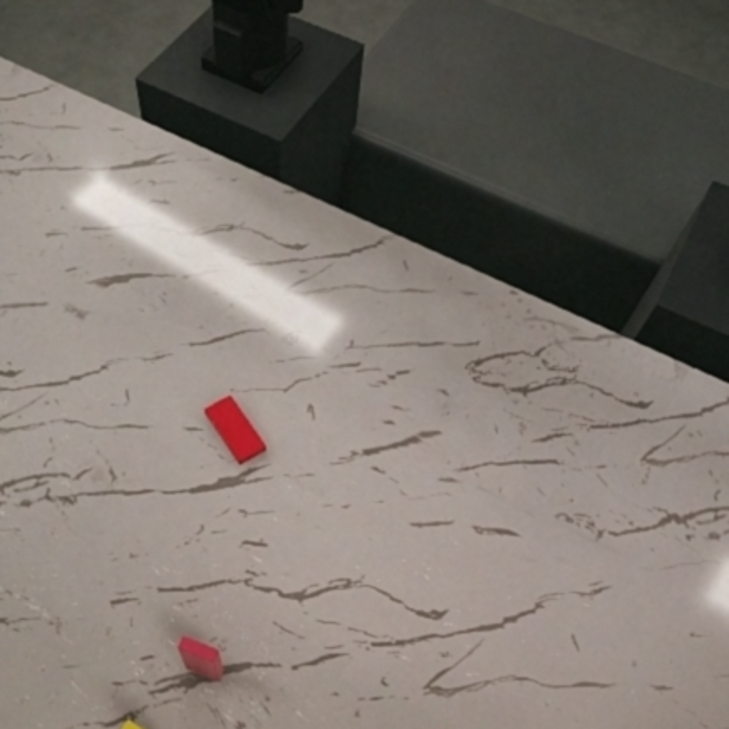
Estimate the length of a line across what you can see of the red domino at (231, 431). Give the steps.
Real size ≈ 2.0 cm
Endpoints: (221, 438), (248, 420)
Size in the image = sqrt((248 - 221)^2 + (438 - 420)^2) = 32 px
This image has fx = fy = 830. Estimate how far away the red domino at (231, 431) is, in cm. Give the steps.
Depth = focal length * real size / size in the image = 830 * 2.0 / 32 = 51.9 cm
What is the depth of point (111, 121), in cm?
65.3
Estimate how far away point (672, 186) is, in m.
0.762
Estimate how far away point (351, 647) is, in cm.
45.4
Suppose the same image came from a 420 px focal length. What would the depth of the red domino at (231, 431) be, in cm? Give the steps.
Depth = focal length * real size / size in the image = 420 * 2.0 / 32 = 26.2 cm
